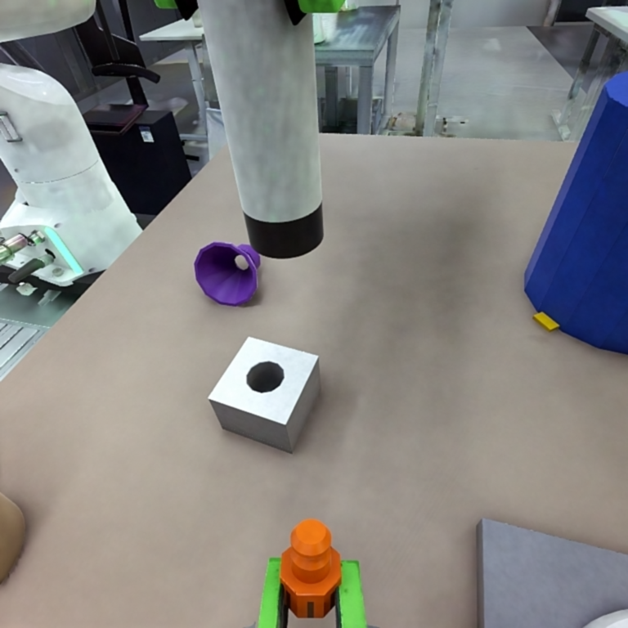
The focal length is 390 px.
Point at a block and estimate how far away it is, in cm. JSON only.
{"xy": [277, 418], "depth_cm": 23.0}
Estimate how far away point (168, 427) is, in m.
0.275
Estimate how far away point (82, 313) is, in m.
0.365
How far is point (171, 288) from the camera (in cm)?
38.3
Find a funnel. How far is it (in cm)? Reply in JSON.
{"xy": [231, 278], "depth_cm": 37.2}
